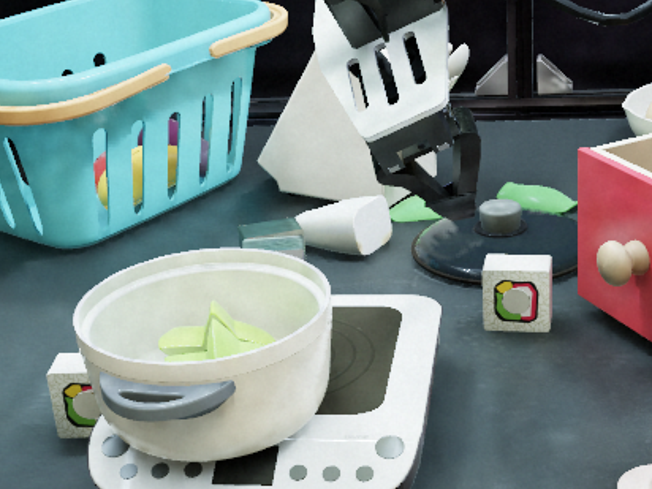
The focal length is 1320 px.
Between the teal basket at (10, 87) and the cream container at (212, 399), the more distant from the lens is the teal basket.
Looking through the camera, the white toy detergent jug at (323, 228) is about 85.4 cm away.
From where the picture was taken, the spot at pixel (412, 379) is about 63.4 cm away.
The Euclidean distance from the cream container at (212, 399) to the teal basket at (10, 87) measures 35.2 cm.
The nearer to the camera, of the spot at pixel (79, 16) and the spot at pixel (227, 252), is the spot at pixel (227, 252).
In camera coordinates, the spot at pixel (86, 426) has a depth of 67.1 cm.
